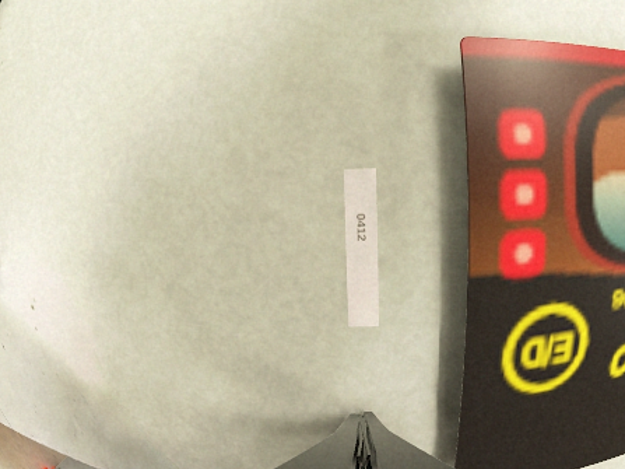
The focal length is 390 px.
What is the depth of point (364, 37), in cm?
14.2
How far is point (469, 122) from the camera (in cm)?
12.5
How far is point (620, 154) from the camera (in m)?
0.125
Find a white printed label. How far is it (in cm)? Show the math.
Position in the image: (360, 277)
Edge pixels: (359, 169), (364, 325)
Size in pixels = √((364 - 359)² + (325 - 169)²) = 156 px
Actual size ≈ 6.1 cm
Distance from the camera = focal length × actual size / size in pixels = 390 × 6.1 / 156 = 15.2 cm
